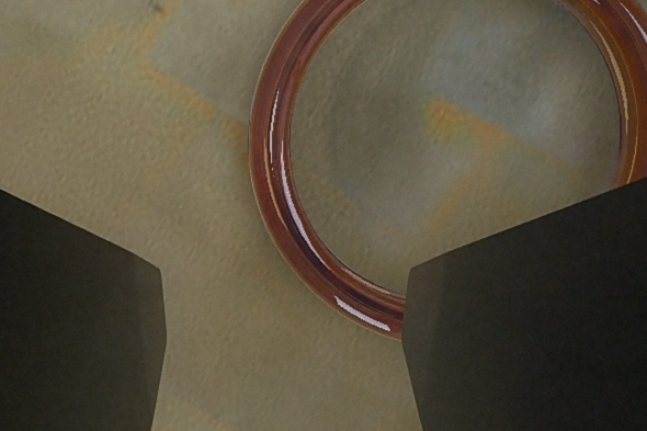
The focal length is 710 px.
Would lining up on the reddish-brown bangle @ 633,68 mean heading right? Yes.
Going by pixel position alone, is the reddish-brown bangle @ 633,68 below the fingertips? No.
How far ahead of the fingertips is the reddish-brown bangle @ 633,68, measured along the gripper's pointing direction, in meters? 0.044
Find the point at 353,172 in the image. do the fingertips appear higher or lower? Lower.
